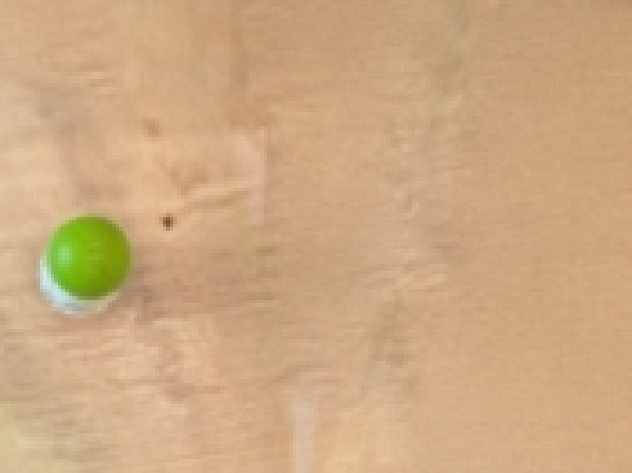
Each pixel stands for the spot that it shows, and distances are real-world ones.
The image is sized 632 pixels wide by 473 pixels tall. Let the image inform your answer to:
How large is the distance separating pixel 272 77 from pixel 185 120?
0.074 meters

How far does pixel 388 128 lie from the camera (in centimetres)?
340.5

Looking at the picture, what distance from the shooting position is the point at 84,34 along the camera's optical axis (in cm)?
338.7

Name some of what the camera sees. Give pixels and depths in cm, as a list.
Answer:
- green ball (106, 250): 324.6 cm

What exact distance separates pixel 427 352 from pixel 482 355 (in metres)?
0.041

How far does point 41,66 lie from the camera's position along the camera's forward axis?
3378 millimetres

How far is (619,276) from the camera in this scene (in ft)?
11.186

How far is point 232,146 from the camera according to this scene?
11.113 ft

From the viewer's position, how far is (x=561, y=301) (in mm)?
3400

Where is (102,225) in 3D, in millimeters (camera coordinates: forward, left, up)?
(3255, 154, 8)

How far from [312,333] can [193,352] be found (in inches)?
3.57

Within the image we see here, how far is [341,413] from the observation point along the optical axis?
3.365 meters

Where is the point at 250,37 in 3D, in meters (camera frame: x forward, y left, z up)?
(3.403, 0.049, 0.150)

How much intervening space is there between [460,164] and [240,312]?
0.203m

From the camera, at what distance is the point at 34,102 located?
337.3cm
